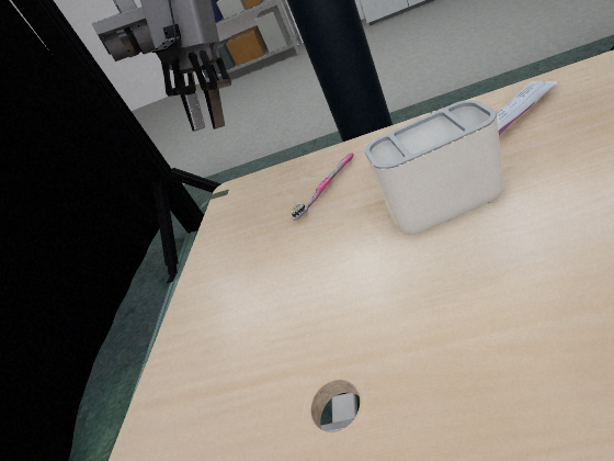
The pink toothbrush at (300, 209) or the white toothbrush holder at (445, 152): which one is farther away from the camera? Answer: The pink toothbrush.
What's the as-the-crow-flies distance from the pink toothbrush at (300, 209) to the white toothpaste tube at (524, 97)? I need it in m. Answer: Approx. 0.39 meters.
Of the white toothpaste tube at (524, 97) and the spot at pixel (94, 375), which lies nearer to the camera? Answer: The white toothpaste tube at (524, 97).
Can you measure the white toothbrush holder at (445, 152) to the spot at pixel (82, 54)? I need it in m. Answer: Approx. 1.52 meters.
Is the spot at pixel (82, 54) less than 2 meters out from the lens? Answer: Yes.
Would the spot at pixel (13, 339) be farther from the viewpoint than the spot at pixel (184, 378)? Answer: Yes.
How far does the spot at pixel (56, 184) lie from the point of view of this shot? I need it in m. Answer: Approx. 1.69 meters.
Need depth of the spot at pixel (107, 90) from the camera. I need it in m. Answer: Approx. 1.55 meters.
